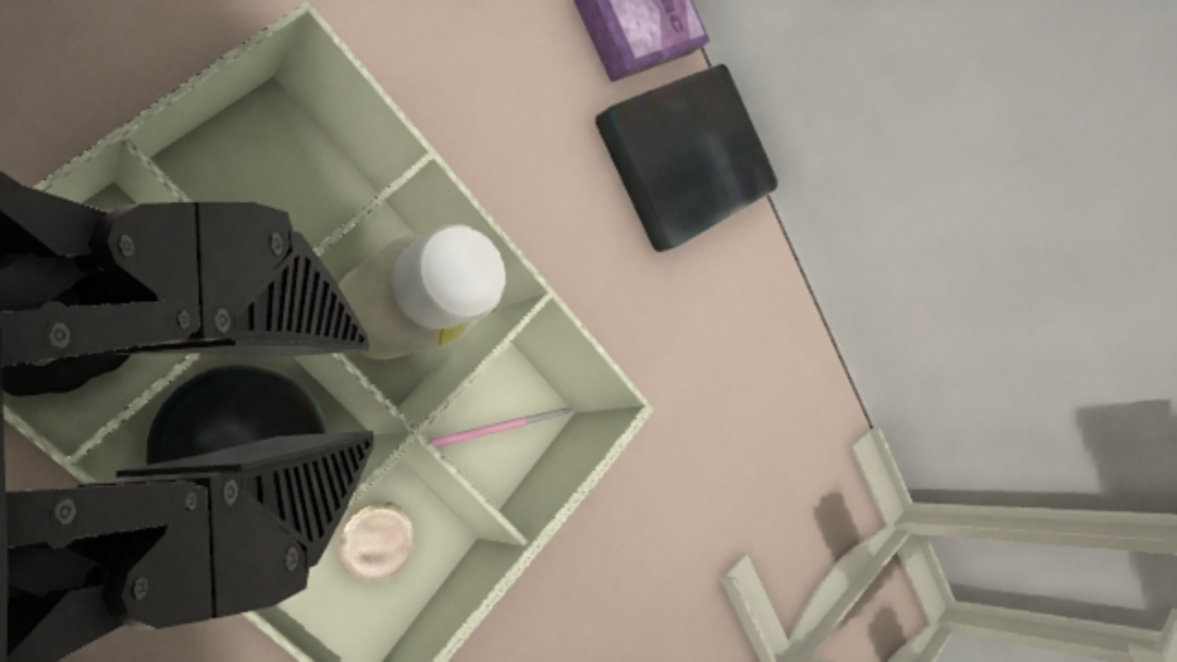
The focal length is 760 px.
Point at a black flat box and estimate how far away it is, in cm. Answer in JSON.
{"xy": [686, 138], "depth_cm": 45.8}
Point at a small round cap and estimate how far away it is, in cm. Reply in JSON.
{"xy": [359, 550], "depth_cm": 31.6}
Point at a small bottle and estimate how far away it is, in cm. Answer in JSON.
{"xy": [436, 302], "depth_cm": 26.7}
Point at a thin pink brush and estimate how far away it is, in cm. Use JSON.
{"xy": [506, 427], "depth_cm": 37.1}
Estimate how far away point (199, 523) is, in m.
0.127
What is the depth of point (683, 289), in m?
0.460
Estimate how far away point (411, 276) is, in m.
0.270
